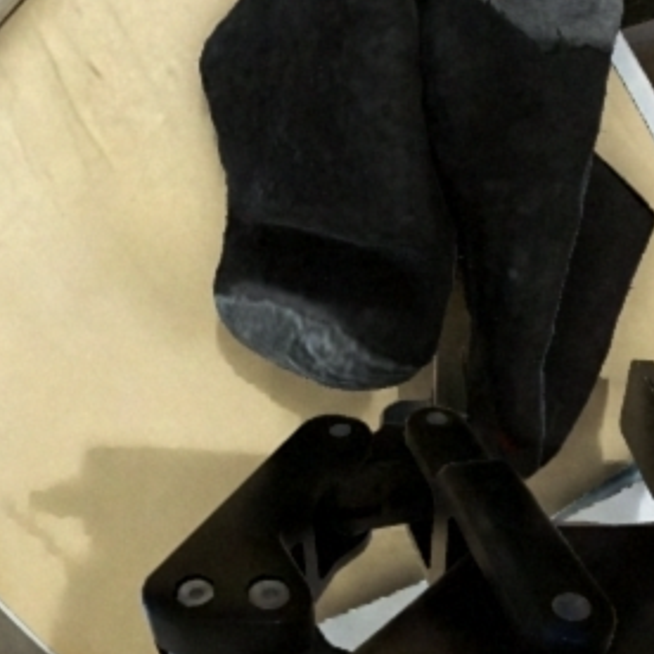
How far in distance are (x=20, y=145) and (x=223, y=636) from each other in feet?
0.56

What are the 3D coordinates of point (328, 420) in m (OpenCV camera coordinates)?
(0.000, 0.018, 0.121)

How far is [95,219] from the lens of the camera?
0.19 meters

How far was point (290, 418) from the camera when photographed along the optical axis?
7.91 inches

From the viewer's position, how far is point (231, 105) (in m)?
0.15

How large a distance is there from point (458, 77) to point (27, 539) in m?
0.25

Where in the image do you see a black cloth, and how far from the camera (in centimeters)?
(420, 131), 11.6 centimeters

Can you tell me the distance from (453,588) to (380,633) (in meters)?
0.01

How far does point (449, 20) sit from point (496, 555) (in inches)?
3.71

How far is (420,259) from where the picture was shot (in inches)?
4.91

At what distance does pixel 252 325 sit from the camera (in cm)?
14.8

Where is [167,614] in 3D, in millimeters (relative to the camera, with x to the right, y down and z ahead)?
(-22, 36, 75)

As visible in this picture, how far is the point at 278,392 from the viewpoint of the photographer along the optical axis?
0.651 feet

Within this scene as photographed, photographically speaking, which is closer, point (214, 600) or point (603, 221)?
point (214, 600)

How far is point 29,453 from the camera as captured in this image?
228 mm

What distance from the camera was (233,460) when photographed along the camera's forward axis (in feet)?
0.69
